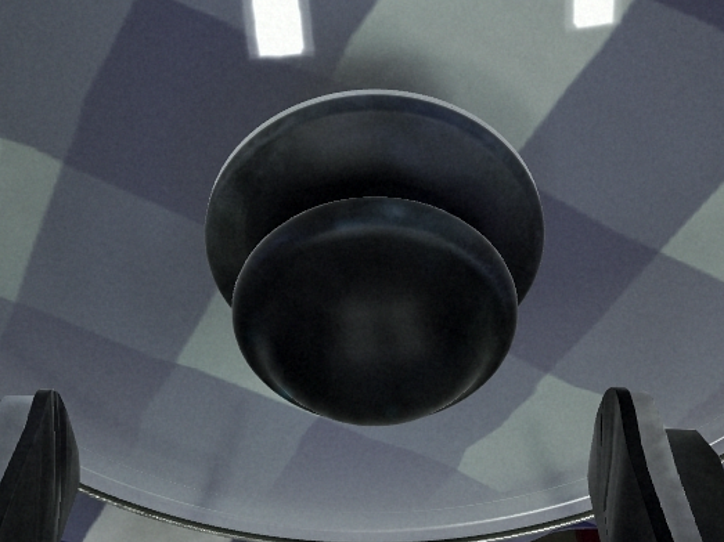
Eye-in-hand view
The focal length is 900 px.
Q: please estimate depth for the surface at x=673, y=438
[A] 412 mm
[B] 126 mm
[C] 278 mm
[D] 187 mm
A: B
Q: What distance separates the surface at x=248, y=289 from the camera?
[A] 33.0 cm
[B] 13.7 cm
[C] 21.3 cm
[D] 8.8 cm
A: B
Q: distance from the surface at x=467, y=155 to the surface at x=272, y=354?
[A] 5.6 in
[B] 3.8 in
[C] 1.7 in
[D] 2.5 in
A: C
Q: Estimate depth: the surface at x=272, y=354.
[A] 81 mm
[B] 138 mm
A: B
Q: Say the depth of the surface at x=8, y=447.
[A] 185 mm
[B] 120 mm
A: B
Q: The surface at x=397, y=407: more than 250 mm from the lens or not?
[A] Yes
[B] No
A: B
